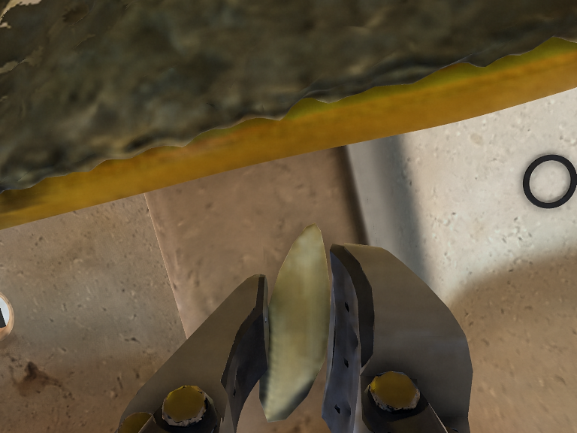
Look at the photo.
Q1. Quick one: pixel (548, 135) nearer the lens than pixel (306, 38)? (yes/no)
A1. No

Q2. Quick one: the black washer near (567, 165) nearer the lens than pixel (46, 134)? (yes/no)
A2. No

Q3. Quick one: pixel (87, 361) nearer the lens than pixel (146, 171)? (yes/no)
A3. No

